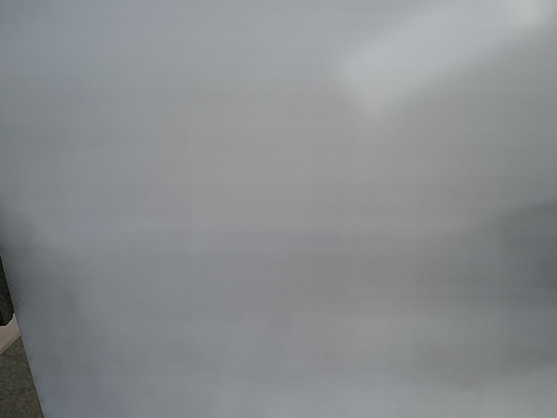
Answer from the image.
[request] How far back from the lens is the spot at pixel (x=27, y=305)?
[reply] 2.5 inches
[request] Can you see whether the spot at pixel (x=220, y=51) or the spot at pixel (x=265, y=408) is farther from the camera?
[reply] the spot at pixel (x=265, y=408)
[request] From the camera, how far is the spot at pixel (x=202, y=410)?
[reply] 2.8 inches
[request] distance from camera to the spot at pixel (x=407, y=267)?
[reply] 2.4 inches
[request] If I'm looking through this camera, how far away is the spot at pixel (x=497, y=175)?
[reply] 2.1 inches
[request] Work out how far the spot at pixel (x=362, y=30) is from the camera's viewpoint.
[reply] 1.9 inches
